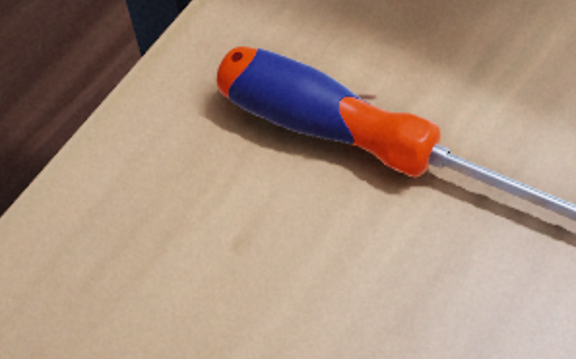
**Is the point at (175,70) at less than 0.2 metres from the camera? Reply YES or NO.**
NO.

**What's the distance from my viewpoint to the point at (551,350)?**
0.392 metres.

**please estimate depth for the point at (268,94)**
0.436 metres.

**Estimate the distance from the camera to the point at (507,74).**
0.467 metres.

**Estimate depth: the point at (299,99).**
0.432 metres.

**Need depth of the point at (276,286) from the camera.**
0.413 metres.

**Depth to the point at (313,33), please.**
0.488 metres.

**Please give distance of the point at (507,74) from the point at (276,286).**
0.154 metres.

